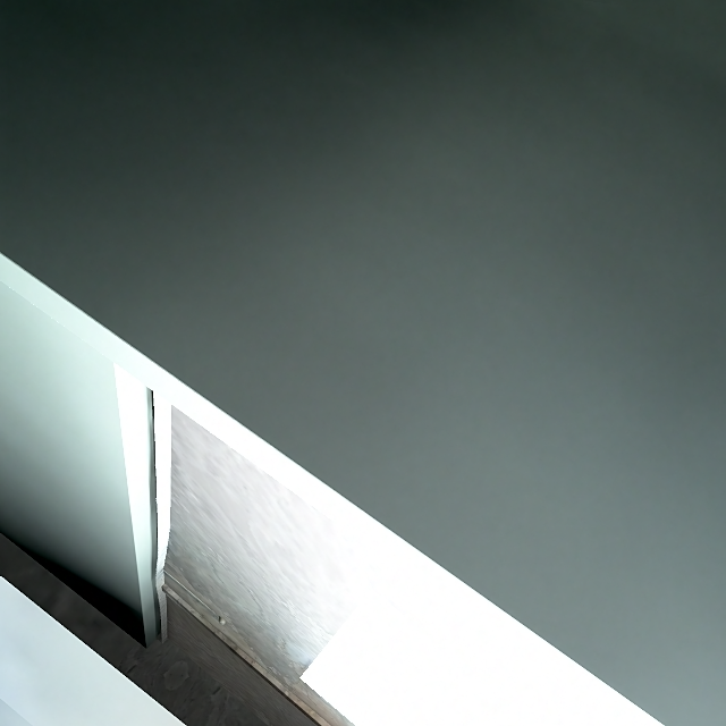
**Tell me if pixel 619,237 is farther away than pixel 22,160.**
Yes

**From the camera's viewpoint, is pixel 112,415 closer in than pixel 686,179?**
Yes

**Checking: how far is pixel 399,230 from my camera right now?**
Approx. 1.54 metres

**i need the depth for pixel 131,168**
Approx. 1.46 metres

**How far from the camera would you say pixel 110,301 is?**
Approx. 1.27 metres

